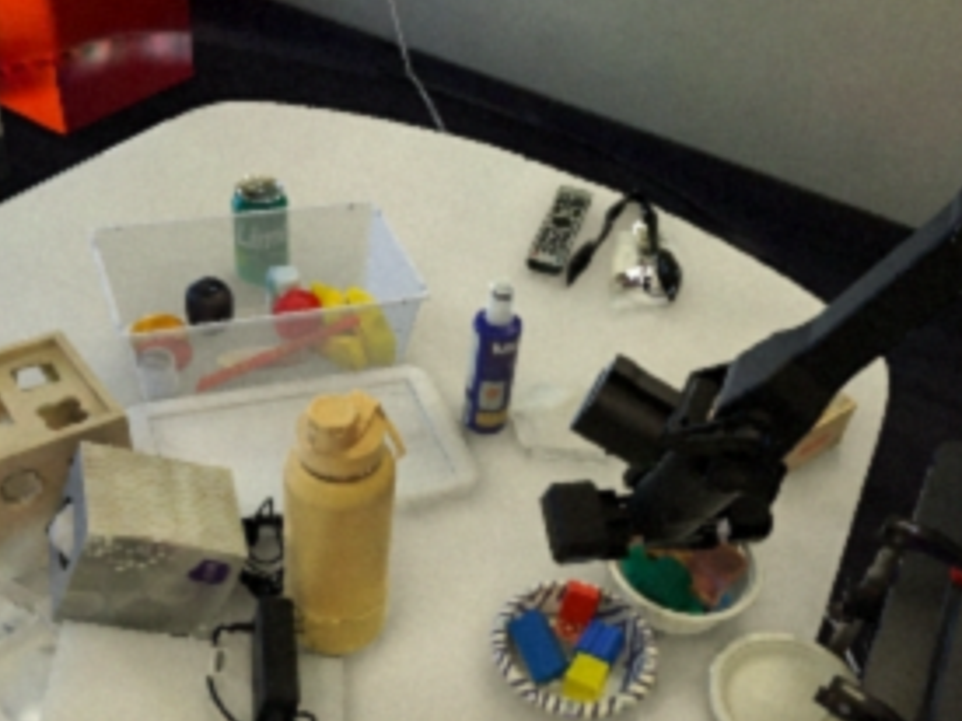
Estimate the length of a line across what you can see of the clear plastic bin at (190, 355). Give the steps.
Actual size: about 35.4 cm
Edges: (112, 316), (419, 271)
Apparent size = sqrt((419 - 112)^2 + (316 - 271)^2) = 310 px
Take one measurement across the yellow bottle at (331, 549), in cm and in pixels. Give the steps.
Actual size: about 8.9 cm
Edges: (283, 549), (391, 549)
Apparent size = 391 - 283 = 108 px
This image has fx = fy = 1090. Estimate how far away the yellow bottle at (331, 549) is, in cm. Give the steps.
Depth = focal length * actual size / apparent size = 1090 * 8.9 / 108 = 89.8 cm
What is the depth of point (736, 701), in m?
1.00
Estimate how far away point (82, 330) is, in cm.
124.1
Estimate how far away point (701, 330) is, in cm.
140.3
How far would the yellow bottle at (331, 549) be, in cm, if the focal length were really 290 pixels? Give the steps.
Depth = focal length * actual size / apparent size = 290 * 8.9 / 108 = 23.9 cm
